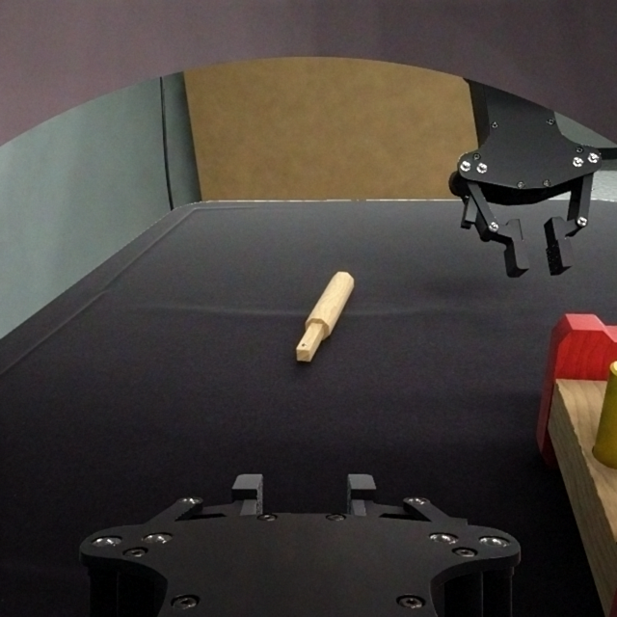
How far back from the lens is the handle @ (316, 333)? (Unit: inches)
16.4 in

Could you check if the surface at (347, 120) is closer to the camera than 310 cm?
yes

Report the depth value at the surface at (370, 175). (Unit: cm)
137.5 cm

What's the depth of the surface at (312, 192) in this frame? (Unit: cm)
142.4 cm

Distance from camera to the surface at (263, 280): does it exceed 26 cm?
yes

